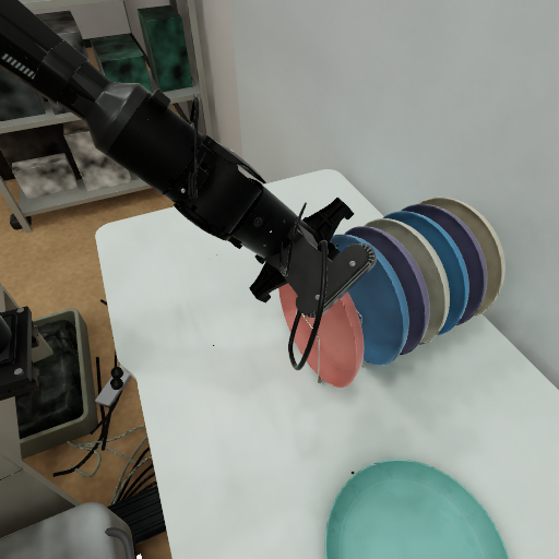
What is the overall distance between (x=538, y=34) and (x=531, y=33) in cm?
1.1

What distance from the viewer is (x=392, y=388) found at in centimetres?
59.7

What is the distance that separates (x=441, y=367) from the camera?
2.035ft

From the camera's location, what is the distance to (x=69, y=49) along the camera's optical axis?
266mm

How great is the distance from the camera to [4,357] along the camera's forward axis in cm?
48.4

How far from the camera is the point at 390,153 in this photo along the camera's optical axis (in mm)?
833

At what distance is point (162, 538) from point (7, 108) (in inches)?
69.87

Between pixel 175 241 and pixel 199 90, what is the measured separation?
1384mm

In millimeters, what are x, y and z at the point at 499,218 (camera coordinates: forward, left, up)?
(633, -349, 96)

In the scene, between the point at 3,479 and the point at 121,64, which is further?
the point at 121,64

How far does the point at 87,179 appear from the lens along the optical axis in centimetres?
204.0

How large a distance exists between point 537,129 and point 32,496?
1.201 meters

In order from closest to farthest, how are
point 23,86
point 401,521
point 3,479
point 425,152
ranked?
point 401,521 < point 425,152 < point 3,479 < point 23,86

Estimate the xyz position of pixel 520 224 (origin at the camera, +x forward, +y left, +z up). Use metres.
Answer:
(0.601, -0.363, 0.083)

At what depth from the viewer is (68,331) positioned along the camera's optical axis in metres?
1.489

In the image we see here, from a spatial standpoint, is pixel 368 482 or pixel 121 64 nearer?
pixel 368 482

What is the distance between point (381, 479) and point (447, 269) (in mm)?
299

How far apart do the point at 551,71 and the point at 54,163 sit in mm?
2107

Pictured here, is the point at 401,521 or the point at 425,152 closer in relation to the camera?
the point at 401,521

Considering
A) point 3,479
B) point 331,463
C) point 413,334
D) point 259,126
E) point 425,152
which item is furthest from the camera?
point 259,126

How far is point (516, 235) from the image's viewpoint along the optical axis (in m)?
0.612

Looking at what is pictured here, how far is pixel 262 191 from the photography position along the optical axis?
1.134 feet

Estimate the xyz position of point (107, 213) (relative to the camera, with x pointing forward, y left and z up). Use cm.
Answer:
(214.2, 92.4, 35.5)
